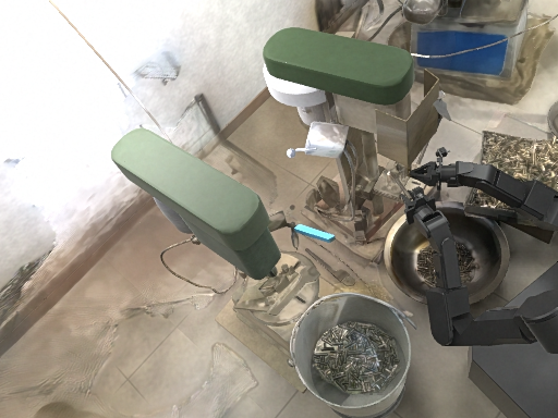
lens-to-green drill press at pixel x=214, y=225 distance	1.28m
range the green drill press at pixel x=214, y=225 to the green press machine at pixel x=353, y=73	0.58m
the grey bucket at pixel x=324, y=316 depth from viewpoint	1.81m
the spot at x=389, y=342 compared to the spot at x=407, y=234, nearer	the spot at x=389, y=342
